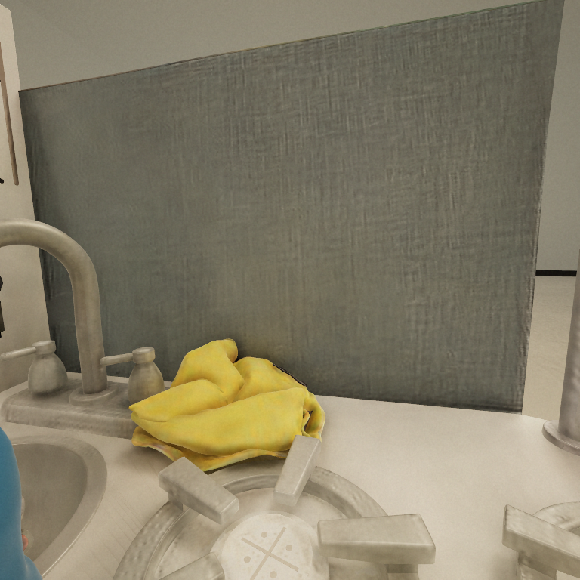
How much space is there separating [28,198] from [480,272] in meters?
0.447

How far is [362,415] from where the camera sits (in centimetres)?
27.4

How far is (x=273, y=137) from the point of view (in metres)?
0.281

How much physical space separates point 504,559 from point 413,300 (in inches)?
6.84

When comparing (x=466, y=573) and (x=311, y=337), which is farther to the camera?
(x=311, y=337)

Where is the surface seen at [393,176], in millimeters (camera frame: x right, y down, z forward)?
(86, -94, 266)

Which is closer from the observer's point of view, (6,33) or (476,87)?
(476,87)

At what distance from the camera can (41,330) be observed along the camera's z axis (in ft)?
1.168

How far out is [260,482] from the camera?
0.192m

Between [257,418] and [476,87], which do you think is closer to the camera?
[257,418]

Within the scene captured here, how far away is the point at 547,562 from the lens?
133 mm

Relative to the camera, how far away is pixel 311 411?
0.246 m

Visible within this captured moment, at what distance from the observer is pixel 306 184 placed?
0.281 meters

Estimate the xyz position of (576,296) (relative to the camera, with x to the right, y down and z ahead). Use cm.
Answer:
(20.1, 0.4, 22.4)

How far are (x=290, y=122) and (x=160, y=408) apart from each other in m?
0.248

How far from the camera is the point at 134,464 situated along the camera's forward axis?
215 millimetres

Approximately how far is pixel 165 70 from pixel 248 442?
12.61 inches

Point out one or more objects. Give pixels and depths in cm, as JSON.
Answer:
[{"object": "spout", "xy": [75, 256], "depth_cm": 24.9}, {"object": "yellow cloth", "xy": [210, 380], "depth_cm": 24.7}, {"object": "tap handle", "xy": [150, 375], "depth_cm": 26.1}]
